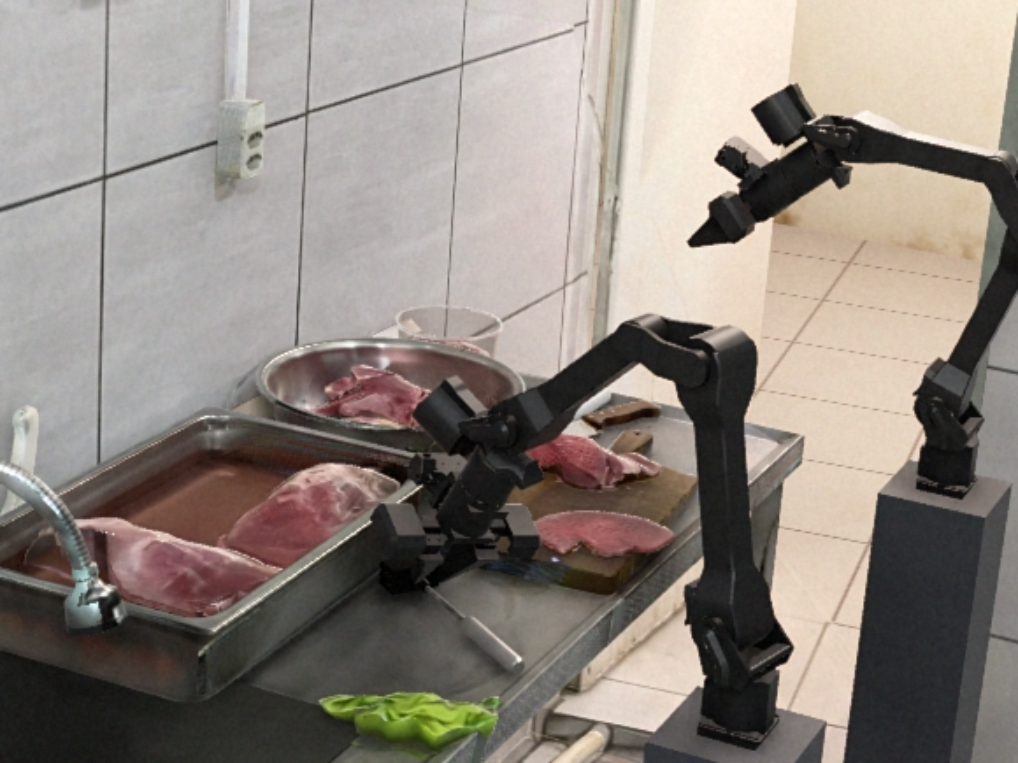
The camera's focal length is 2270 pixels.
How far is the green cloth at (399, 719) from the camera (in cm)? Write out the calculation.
Real span ≈ 15.8 cm
Endpoints: (333, 716), (494, 725)
Span in the image = √((494 - 333)² + (725 - 716)²) = 161 px
Distance = focal length · real span / span in the image = 2270 · 15.8 / 161 = 222.8 cm
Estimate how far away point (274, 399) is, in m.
2.74
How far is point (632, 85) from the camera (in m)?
3.74
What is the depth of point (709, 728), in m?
2.22
